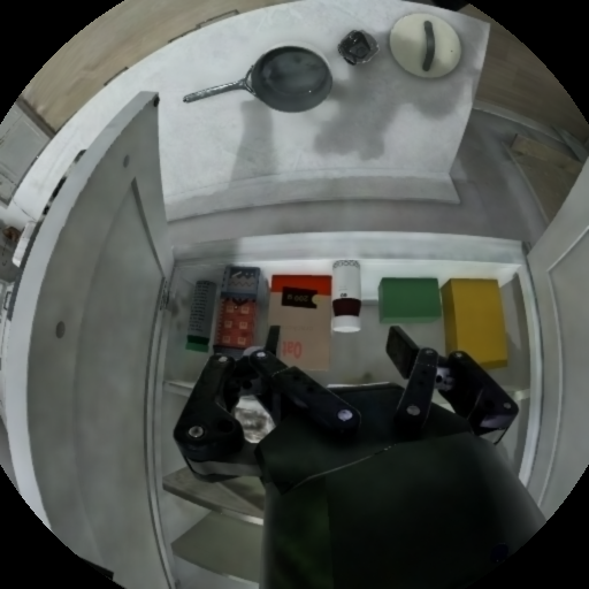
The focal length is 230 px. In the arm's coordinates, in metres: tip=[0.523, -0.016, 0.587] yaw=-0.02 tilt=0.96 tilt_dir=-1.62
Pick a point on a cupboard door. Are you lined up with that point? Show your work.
Cupboard door: pixel (119, 219)
Going straight down, the gripper lands at: (322, 56)
Error right in the picture ≈ -0.188 m
Error up in the picture ≈ 0.039 m (as if seen from straight overhead; perspective puts the point's pixel below the landing spot)
Picture right, in the arm's axes = (cos(yaw), sin(yaw)) = (cos(-0.02), sin(-0.02)) = (1.000, -0.020)
Picture up, in the arm's axes = (-sin(yaw), cos(yaw)) = (0.020, 1.000)
Move = error right * picture right + error up * picture up = -0.188 * (1.000, -0.020) + 0.039 * (0.020, 1.000) = (-0.187, 0.043) m
New position = tip + move = (0.523, -0.016) + (-0.187, 0.043) = (0.336, 0.027) m
Distance to move = sqrt((-0.187)^2 + 0.043^2) = 0.192 m
Lined up (within 0.02 m)? 0.192 >= 0.02, so no
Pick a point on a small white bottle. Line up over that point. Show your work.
Small white bottle: pixel (352, 305)
Going straight down, the gripper lands at: (322, 56)
Error right in the picture ≈ 0.057 m
Error up in the picture ≈ -0.171 m
Picture right, in the arm's axes = (cos(yaw), sin(yaw)) = (cos(-0.02), sin(-0.02)) = (1.000, -0.020)
Picture up, in the arm's axes = (-sin(yaw), cos(yaw)) = (0.020, 1.000)
Move = error right * picture right + error up * picture up = 0.057 * (1.000, -0.020) + (-0.171) * (0.020, 1.000) = (0.054, -0.172) m
New position = tip + move = (0.523, -0.016) + (0.054, -0.172) = (0.577, -0.188) m
Distance to move = sqrt(0.054^2 + (-0.172)^2) = 0.180 m
Lined up before the move (within 0.02 m)? 0.180 >= 0.02, so no
